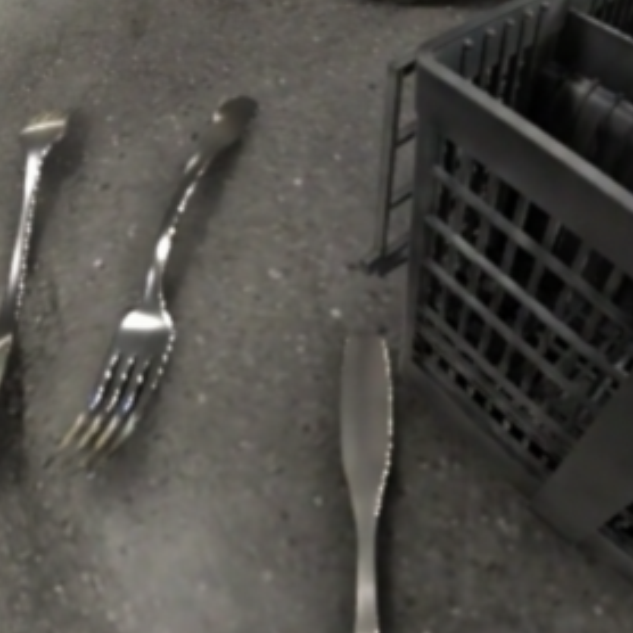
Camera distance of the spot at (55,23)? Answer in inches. Approximately 14.2 inches.
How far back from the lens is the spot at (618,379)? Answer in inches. Approximately 4.3 inches.
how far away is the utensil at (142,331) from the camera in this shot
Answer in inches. Approximately 8.4 inches.
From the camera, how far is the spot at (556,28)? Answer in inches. Approximately 5.2 inches.
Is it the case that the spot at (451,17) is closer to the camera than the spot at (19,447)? No.
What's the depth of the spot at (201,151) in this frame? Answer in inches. Approximately 9.8 inches.
